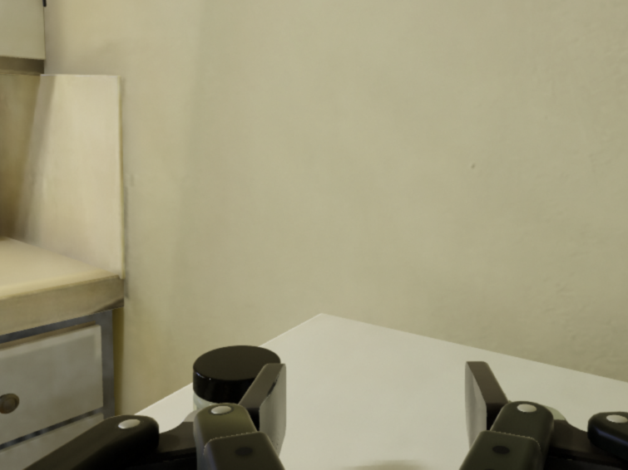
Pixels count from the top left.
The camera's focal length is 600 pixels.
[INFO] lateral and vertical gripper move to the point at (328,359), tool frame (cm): 5 to the left, then 9 down
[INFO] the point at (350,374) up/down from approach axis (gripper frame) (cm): 10 down
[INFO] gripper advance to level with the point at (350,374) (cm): 30
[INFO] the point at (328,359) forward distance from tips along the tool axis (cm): 33
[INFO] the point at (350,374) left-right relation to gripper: left
